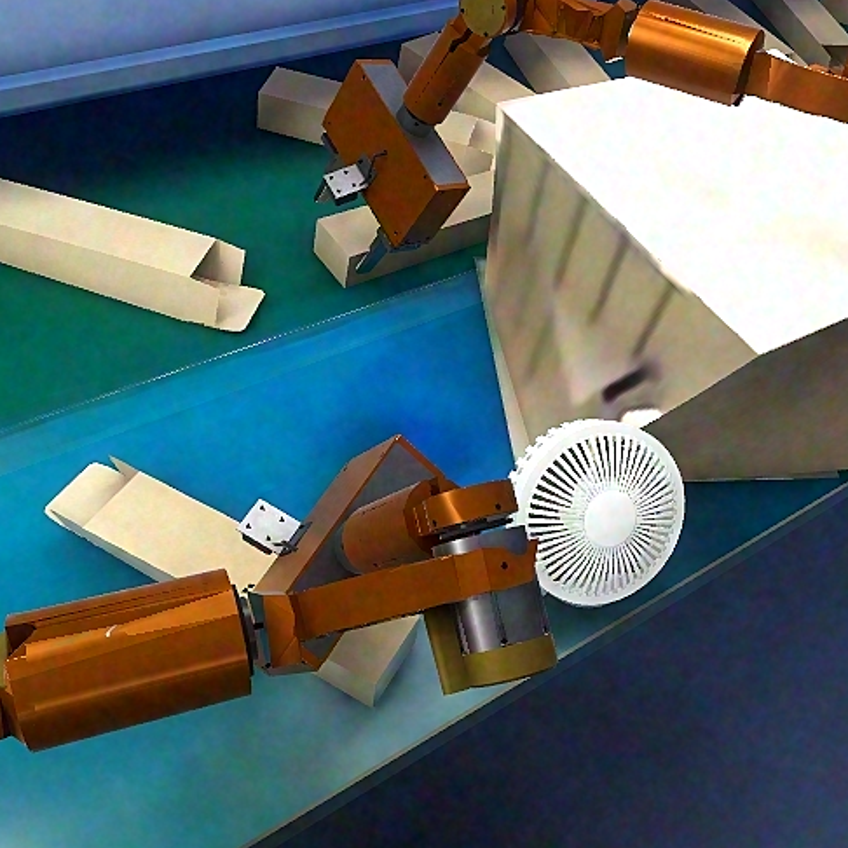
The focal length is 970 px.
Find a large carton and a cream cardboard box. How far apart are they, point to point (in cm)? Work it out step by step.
Large carton: at (560, 285), depth ≈ 87.1 cm
Cream cardboard box: at (30, 231), depth ≈ 94.5 cm
Offset across the image ≈ 51.5 cm
Depth offset = 94.5 − 87.1 = 7.4 cm
Distance = √(offset across the image² + depth offset²) = √(51.5² + 7.4²) = 52.0 cm
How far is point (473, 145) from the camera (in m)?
1.219
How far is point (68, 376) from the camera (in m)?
0.896
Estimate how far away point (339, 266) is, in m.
1.019
